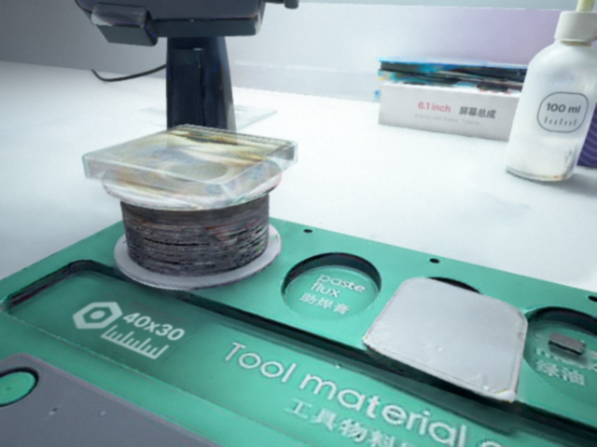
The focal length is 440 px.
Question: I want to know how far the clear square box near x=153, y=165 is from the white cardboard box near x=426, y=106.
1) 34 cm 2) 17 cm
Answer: 1

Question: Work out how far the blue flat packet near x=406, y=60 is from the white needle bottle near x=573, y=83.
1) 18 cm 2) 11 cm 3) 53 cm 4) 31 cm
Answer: 1

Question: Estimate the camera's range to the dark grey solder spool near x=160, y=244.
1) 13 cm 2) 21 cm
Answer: 1

